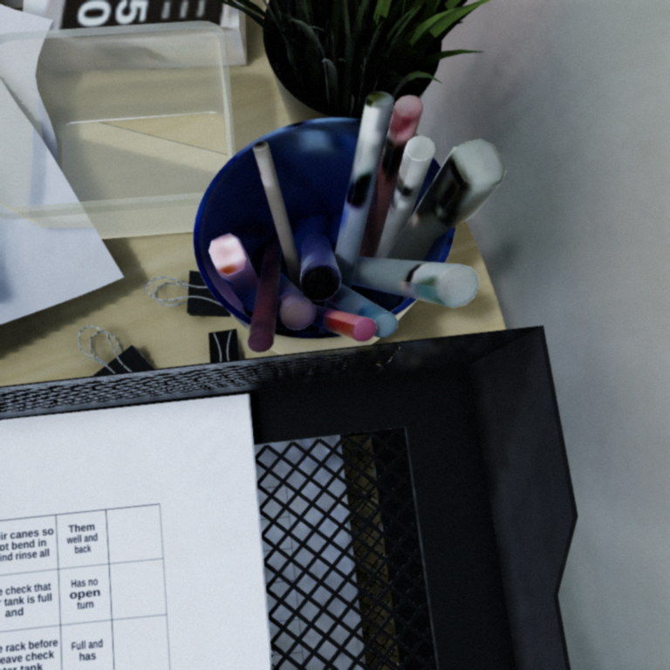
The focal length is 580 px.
How far back from the lens is the whitish marker at pixel (x=424, y=278), in inches? Just the number.
8
How far back from the lens is the binder clip at pixel (x=199, y=290), in inches? Just the number.
13
How far back from the lens is the spot at (x=79, y=618), in inches? Just the number.
7
How far back from the lens is the spot at (x=427, y=340), in inches? Just the number.
5
